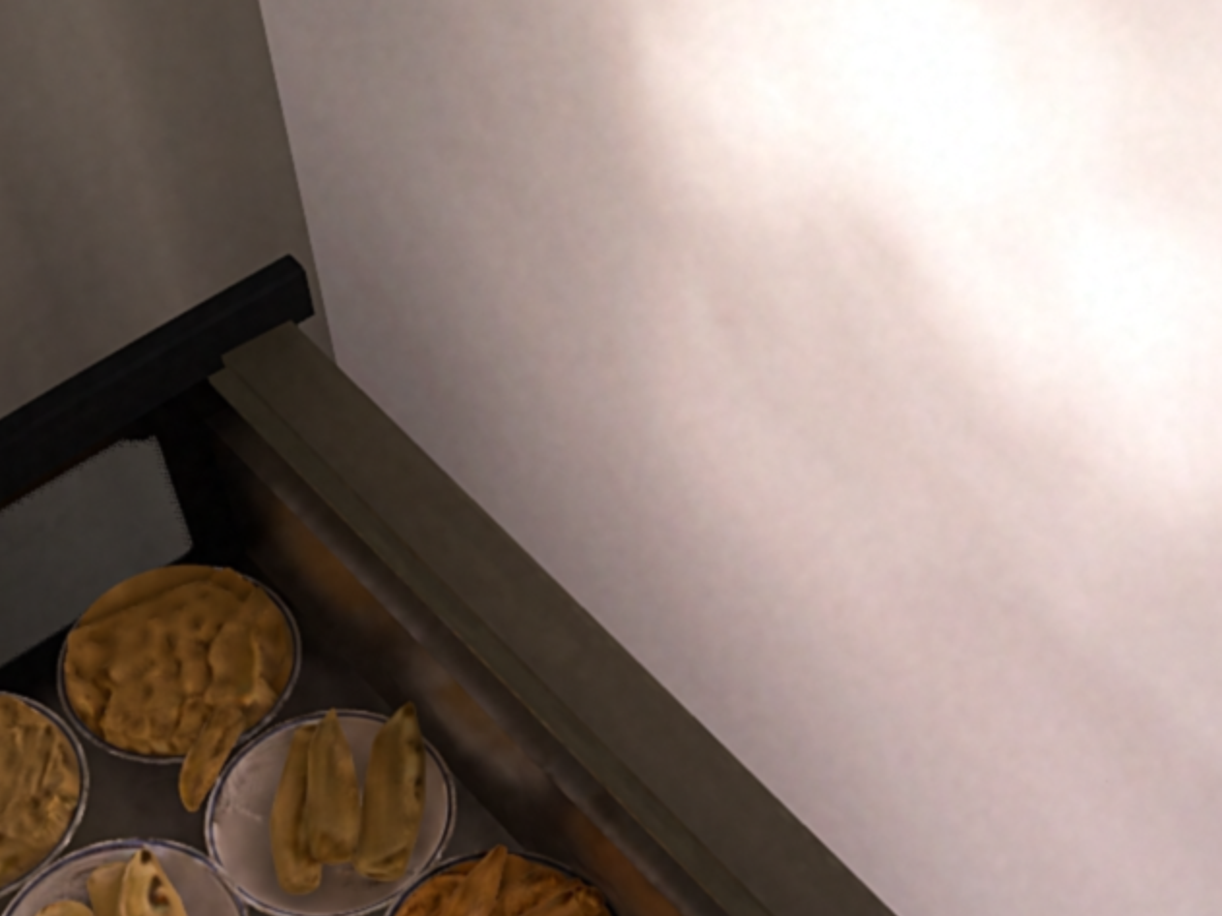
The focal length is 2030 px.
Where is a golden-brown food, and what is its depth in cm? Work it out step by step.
Pixel: (221, 672)
Endpoints: (116, 746), (240, 575)
Apparent size = sqrt((240 - 116)**2 + (746 - 575)**2) = 211 px
True size ~ 12.7 cm
Depth = focal length * true size / apparent size = 2030 * 12.7 / 211 = 122.2 cm
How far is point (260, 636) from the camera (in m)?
1.198
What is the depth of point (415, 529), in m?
1.089
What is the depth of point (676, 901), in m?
1.045
